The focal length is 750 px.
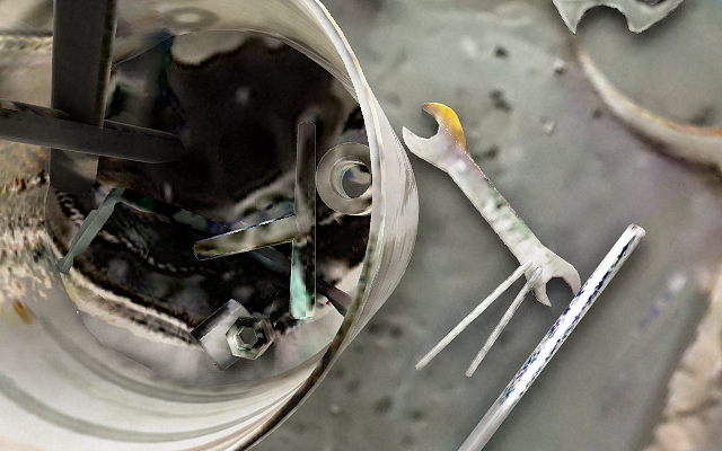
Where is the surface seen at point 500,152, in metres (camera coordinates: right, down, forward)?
(0.053, -0.028, 0.286)

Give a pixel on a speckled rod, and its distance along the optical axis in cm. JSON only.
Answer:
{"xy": [557, 336], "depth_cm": 26.9}

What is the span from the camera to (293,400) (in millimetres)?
140

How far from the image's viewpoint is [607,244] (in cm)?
28.0

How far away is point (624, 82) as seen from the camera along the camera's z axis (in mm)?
281

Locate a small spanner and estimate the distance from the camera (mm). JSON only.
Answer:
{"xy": [433, 149], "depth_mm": 286}

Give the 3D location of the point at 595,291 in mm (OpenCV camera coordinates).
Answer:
(84, 24, 268)

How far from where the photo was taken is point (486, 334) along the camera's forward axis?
28.6cm

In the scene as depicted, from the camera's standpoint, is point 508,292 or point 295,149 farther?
point 508,292

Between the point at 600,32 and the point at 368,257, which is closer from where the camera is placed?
the point at 368,257

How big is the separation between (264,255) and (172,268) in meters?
0.030

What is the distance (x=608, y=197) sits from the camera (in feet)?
0.920

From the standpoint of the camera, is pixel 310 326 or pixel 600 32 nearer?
pixel 310 326

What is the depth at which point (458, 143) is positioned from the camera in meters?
0.284

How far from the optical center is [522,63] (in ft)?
0.938

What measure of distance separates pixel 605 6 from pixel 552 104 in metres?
0.042

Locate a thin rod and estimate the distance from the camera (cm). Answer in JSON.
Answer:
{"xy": [505, 316], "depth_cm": 28.0}

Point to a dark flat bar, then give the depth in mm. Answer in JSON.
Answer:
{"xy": [71, 94], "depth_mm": 189}

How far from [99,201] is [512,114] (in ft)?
0.503

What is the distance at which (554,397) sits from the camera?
282mm

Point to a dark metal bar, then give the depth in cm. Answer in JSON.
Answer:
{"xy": [128, 146], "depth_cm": 21.1}

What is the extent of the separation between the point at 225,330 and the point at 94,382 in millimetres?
38
